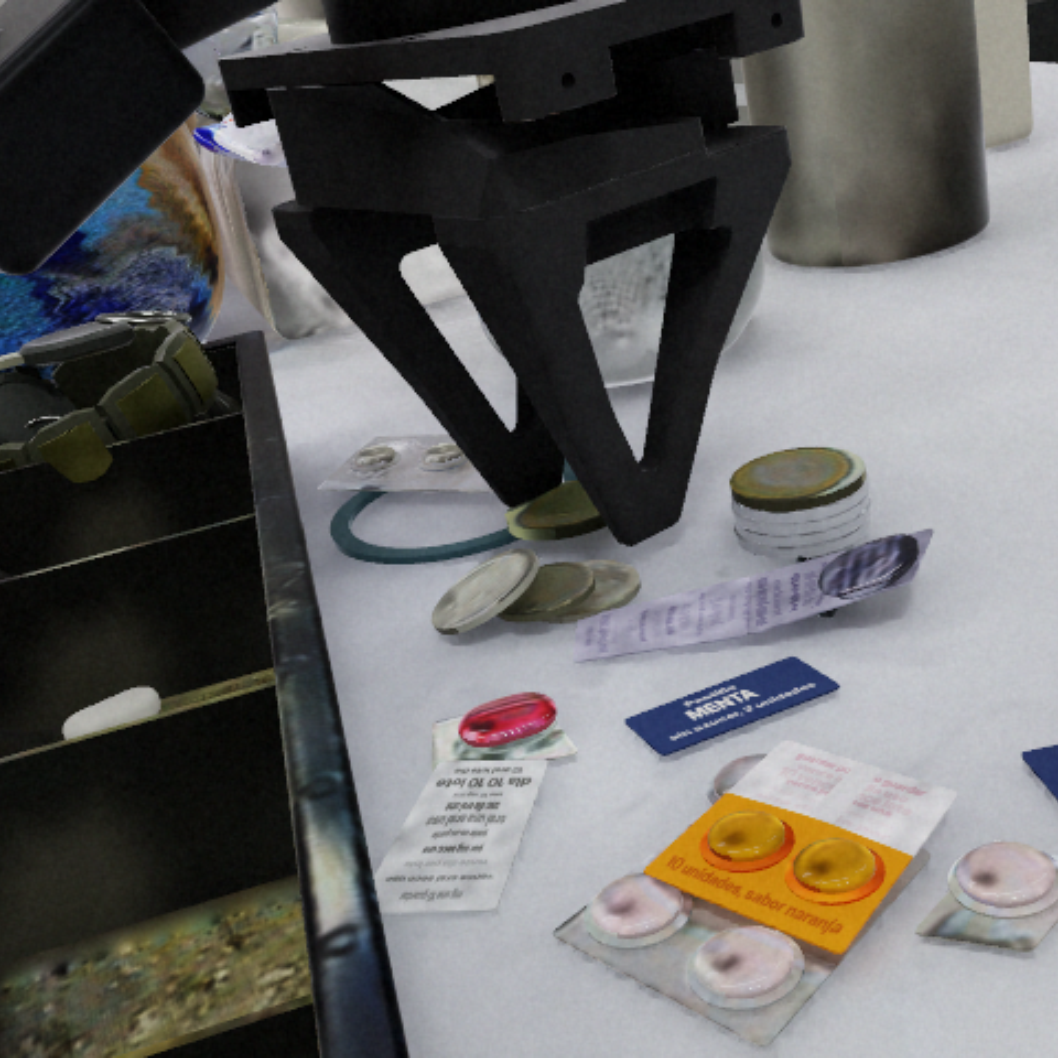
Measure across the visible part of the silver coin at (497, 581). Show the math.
True size ≈ 2.3 cm
Edge pixels: (436, 627), (535, 553)
Apparent size = √((535 − 436)² + (627 − 553)²) = 124 px
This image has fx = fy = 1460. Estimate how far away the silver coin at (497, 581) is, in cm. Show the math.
Distance from the camera = focal length × true size / apparent size = 1460 × 2.3 / 124 = 27.1 cm
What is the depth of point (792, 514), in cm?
27.7
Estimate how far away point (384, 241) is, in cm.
28.8
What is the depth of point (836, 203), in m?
0.45
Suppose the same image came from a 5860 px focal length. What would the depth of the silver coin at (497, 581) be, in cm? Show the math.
Distance from the camera = focal length × true size / apparent size = 5860 × 2.3 / 124 = 108.7 cm
